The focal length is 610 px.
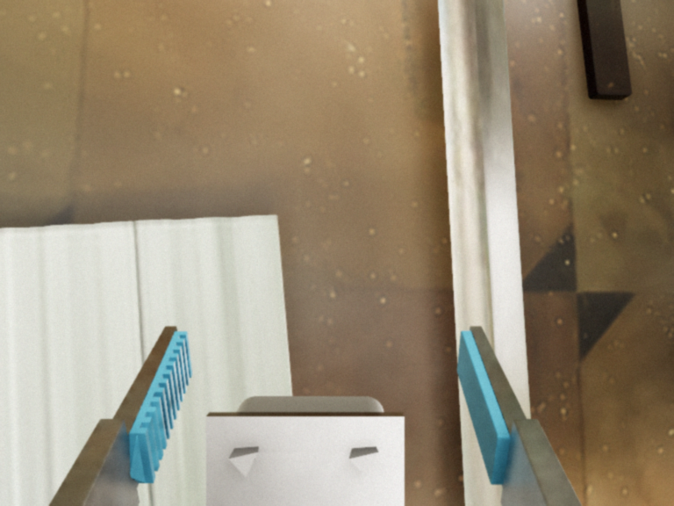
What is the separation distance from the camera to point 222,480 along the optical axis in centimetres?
8.4

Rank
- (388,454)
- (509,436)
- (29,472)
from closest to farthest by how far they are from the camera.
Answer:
1. (388,454)
2. (509,436)
3. (29,472)

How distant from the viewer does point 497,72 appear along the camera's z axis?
14.08 inches

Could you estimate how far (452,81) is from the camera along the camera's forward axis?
0.354 m

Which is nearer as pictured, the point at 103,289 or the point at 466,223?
the point at 103,289

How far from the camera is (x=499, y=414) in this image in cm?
15.5

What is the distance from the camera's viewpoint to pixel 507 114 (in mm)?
363

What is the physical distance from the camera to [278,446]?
0.274ft

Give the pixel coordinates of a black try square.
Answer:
[612, 56]

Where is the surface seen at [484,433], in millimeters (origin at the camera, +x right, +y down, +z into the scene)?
(39, 47, 160)

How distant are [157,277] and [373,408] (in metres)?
0.224

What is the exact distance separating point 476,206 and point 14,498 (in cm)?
26.6

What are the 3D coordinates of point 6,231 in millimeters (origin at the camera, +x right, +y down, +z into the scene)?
(-153, -10, 283)

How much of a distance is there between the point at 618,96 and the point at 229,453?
16.18 inches

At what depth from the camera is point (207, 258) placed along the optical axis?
30.3 cm

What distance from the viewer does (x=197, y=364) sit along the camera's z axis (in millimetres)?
298

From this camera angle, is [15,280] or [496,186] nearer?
[15,280]

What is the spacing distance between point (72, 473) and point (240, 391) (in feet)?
0.566
